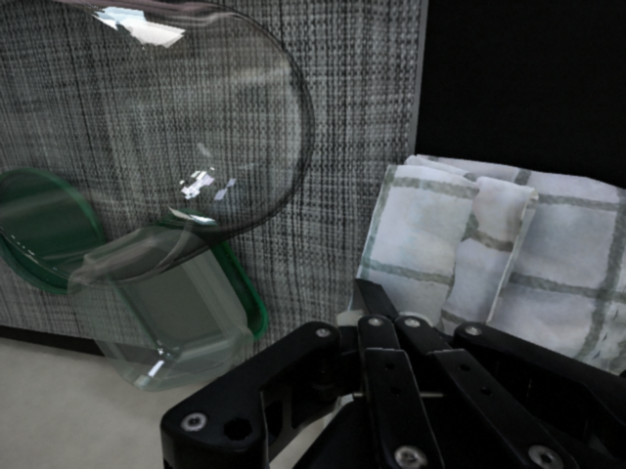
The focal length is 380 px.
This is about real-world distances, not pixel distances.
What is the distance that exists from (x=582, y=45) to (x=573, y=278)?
3.65 inches

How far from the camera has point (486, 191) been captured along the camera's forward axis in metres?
0.14

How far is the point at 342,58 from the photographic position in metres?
0.17

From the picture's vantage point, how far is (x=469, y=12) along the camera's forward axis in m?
0.15

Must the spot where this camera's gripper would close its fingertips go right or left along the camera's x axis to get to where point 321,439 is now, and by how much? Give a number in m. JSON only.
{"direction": "left", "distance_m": 0.021}

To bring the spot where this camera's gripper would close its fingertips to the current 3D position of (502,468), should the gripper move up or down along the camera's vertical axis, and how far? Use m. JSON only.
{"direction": "down", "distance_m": 0.017}

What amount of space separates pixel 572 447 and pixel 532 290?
3.53 inches

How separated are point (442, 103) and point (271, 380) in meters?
0.14

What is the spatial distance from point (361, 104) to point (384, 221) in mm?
58

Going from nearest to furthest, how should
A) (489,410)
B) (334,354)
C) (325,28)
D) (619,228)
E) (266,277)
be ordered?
(489,410) < (334,354) < (619,228) < (325,28) < (266,277)

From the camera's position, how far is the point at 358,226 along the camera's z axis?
0.20m

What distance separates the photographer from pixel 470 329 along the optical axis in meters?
0.12

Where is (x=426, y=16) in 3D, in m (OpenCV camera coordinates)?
(0.047, -0.091, 0.156)

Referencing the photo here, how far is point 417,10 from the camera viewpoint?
15.6 cm

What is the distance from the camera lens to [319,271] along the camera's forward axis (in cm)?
21.1

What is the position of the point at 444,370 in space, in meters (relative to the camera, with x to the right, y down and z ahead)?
(0.033, 0.035, 0.095)

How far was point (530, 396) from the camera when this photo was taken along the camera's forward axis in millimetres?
108

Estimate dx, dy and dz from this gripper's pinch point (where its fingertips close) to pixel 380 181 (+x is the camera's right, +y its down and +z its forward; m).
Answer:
(0.010, -0.056, 0.014)

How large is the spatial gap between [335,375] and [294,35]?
0.476 feet

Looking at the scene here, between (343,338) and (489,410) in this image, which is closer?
(489,410)

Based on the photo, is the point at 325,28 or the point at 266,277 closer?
the point at 325,28

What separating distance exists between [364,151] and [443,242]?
6.0cm

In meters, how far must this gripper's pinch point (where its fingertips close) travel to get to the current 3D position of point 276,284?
0.07

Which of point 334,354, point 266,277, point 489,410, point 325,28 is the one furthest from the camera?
point 266,277

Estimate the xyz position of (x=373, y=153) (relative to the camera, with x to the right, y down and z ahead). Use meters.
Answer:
(0.029, -0.039, 0.181)

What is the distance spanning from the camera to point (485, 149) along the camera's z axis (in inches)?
6.69

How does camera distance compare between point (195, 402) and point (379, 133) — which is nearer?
point (195, 402)
